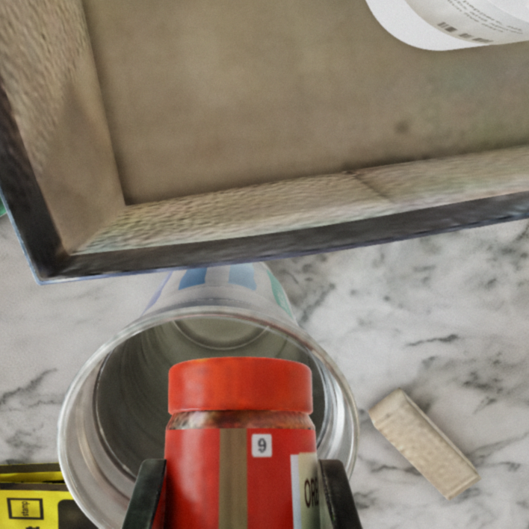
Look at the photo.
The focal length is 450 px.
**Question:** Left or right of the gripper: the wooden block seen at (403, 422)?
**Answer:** right

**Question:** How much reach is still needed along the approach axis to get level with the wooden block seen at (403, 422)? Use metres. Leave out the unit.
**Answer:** 0.123

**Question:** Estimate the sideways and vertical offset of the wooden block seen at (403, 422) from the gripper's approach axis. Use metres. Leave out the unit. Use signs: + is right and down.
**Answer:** [0.096, 0.075]

